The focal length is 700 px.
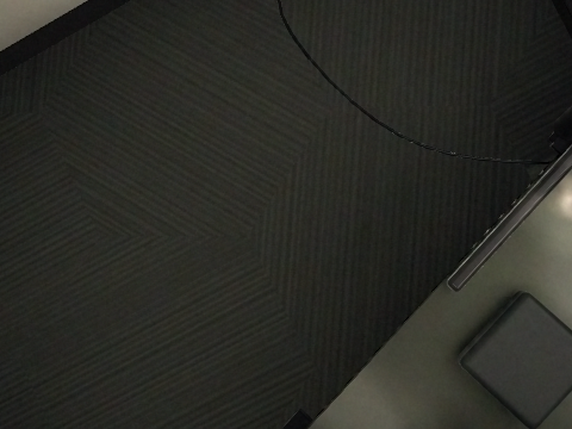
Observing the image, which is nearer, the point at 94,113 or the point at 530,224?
the point at 530,224

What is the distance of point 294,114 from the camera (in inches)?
67.70

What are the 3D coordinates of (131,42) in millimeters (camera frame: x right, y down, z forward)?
(-391, -438, 1801)

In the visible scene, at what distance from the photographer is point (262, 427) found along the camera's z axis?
5.541ft

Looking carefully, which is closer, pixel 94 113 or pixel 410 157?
pixel 410 157

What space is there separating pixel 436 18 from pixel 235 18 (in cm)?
49.7

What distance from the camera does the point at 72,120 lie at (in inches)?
71.46

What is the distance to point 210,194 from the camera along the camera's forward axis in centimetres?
174.3

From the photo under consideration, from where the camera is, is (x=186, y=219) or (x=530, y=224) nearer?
(x=530, y=224)

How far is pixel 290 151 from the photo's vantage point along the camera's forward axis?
5.631 feet

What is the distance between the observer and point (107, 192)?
178.8 cm

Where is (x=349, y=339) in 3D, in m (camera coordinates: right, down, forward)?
(0.152, 0.297, 1.666)

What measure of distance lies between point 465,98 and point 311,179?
415 millimetres

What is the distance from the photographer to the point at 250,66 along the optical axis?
174.5cm

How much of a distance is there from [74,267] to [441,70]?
40.60 inches

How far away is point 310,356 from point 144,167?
2.050 feet

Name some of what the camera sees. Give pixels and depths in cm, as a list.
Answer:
- black box (513,362): 77.4 cm

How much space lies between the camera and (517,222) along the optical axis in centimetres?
79.9
